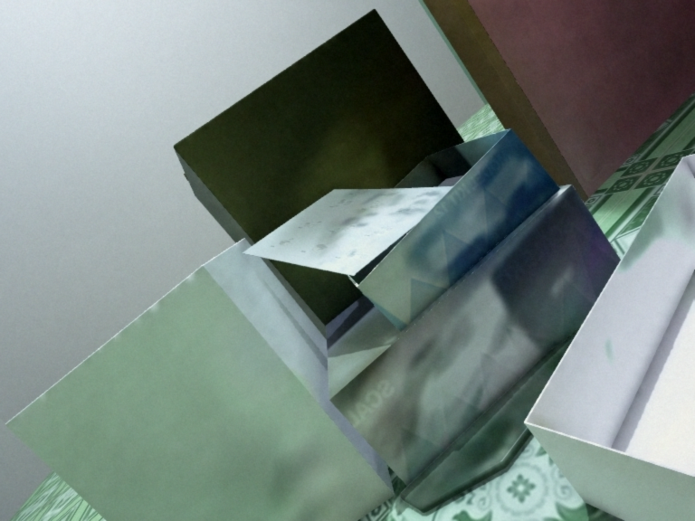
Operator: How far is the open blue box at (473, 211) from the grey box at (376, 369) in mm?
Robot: 172 mm.
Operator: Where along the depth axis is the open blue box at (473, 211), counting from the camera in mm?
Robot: 358 mm.
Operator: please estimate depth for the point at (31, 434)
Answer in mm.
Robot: 331 mm.
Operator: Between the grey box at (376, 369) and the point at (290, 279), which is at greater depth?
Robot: The point at (290, 279).
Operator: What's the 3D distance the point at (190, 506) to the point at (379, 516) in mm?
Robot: 174 mm.
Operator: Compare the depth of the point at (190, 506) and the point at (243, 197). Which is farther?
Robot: The point at (243, 197).
